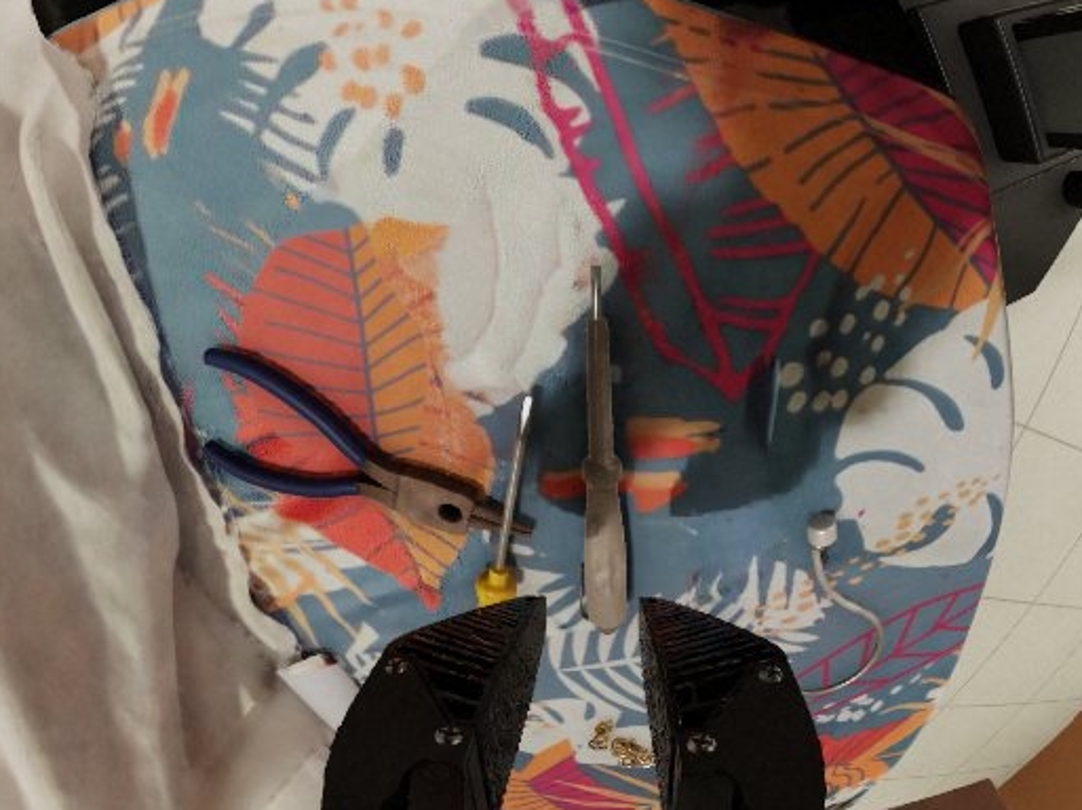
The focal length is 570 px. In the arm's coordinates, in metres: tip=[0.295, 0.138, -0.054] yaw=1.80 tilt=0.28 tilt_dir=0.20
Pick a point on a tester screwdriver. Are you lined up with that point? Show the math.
Tester screwdriver: pixel (610, 560)
Where the gripper would land: (596, 543)
Offset right in the image ≈ 0.005 m
Offset up in the image ≈ -0.006 m
Image right, in the arm's axes = (cos(yaw), sin(yaw)) = (cos(1.80), sin(1.80)) = (-0.227, 0.974)
Image up, in the arm's axes = (-sin(yaw), cos(yaw)) = (-0.974, -0.227)
Move = offset right × image right + offset up × image up = 0.005 × (-0.227, 0.974) + (-0.006) × (-0.974, -0.227) = (0.005, 0.006) m
Goal = tip + move = (0.295, 0.138) + (0.005, 0.006) = (0.300, 0.144) m
Distance to move = √(0.005² + 0.006²) = 0.008 m
Lined up (within 0.02 m)? 0.008 < 0.02, so yes
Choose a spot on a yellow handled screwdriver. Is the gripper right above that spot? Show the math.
Yellow handled screwdriver: pixel (503, 589)
Where the gripper would land: (596, 543)
Offset right in the image ≈ -0.033 m
Offset up in the image ≈ -0.024 m
Image right, in the arm's axes = (cos(yaw), sin(yaw)) = (cos(1.80), sin(1.80)) = (-0.227, 0.974)
Image up, in the arm's axes = (-sin(yaw), cos(yaw)) = (-0.974, -0.227)
Move = offset right × image right + offset up × image up = -0.033 × (-0.227, 0.974) + (-0.024) × (-0.974, -0.227) = (0.031, -0.027) m
Goal = tip + move = (0.295, 0.138) + (0.031, -0.027) = (0.326, 0.111) m
Distance to move = √(0.031² + (-0.027)²) = 0.041 m
Lined up (within 0.02 m)? 0.041 ≥ 0.02, so no
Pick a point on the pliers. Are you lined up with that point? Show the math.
Pliers: pixel (416, 486)
Where the gripper would land: (596, 543)
Offset right in the image ≈ -0.060 m
Offset up in the image ≈ 0.017 m
Image right, in the arm's axes = (cos(yaw), sin(yaw)) = (cos(1.80), sin(1.80)) = (-0.227, 0.974)
Image up, in the arm's axes = (-sin(yaw), cos(yaw)) = (-0.974, -0.227)
Move = offset right × image right + offset up × image up = -0.060 × (-0.227, 0.974) + 0.017 × (-0.974, -0.227) = (-0.003, -0.062) m
Goal = tip + move = (0.295, 0.138) + (-0.003, -0.062) = (0.292, 0.076) m
Distance to move = √((-0.003)² + (-0.062)²) = 0.062 m
Lined up (within 0.02 m)? 0.062 ≥ 0.02, so no
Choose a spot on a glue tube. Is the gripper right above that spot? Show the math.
Glue tube: pixel (323, 676)
Where the gripper would land: (596, 543)
Offset right in the image ≈ -0.134 m
Offset up in the image ≈ -0.102 m
Image right, in the arm's axes = (cos(yaw), sin(yaw)) = (cos(1.80), sin(1.80)) = (-0.227, 0.974)
Image up, in the arm's axes = (-sin(yaw), cos(yaw)) = (-0.974, -0.227)
Move = offset right × image right + offset up × image up = -0.134 × (-0.227, 0.974) + (-0.102) × (-0.974, -0.227) = (0.130, -0.107) m
Goal = tip + move = (0.295, 0.138) + (0.130, -0.107) = (0.425, 0.031) m
Distance to move = √(0.130² + (-0.107)²) = 0.168 m
Lined up (within 0.02 m)? 0.168 ≥ 0.02, so no
